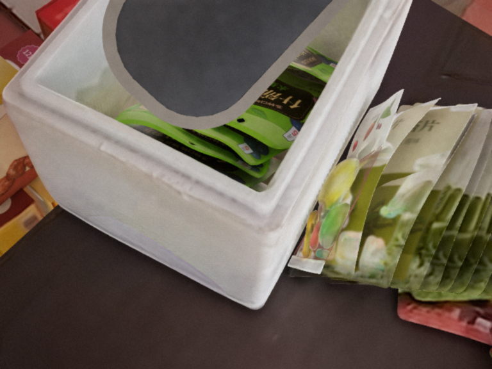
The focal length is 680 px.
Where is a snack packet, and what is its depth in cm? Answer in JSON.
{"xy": [351, 169], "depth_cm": 56.0}
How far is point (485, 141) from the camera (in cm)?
57.8
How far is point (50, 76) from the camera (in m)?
0.472
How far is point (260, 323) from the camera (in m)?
0.568
